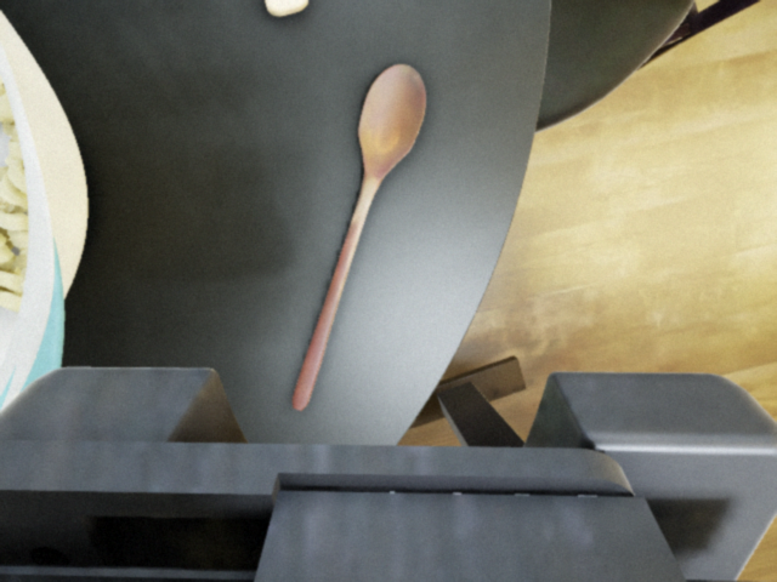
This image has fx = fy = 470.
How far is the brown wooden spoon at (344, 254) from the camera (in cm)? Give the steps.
Actual size ≈ 24.1 cm
Edge pixels: (294, 408), (408, 65)
Size in pixels = √((408 − 294)² + (408 − 65)²) = 361 px
Distance from the camera = focal length × actual size ÷ size in pixels = 470 × 24.1 ÷ 361 = 31.4 cm
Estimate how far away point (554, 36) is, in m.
0.599
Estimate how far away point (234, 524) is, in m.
0.041
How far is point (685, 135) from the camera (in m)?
1.126
